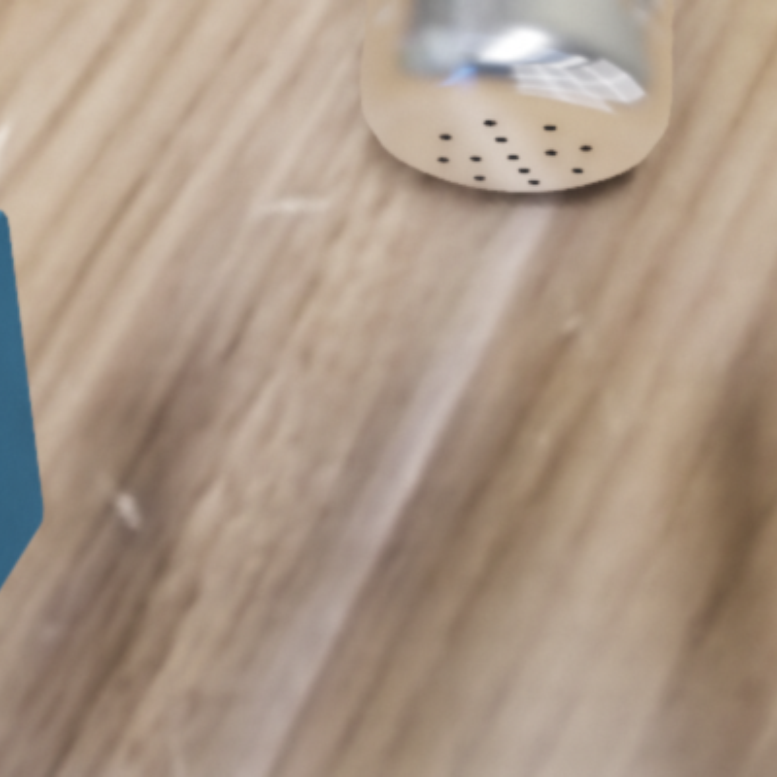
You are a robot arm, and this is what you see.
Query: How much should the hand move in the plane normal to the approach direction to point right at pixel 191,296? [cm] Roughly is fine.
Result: 3 left / 2 down
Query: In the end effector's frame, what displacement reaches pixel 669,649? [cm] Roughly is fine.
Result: 2 right / 5 down / 4 forward
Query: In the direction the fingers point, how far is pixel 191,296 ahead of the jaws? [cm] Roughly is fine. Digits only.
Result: 7
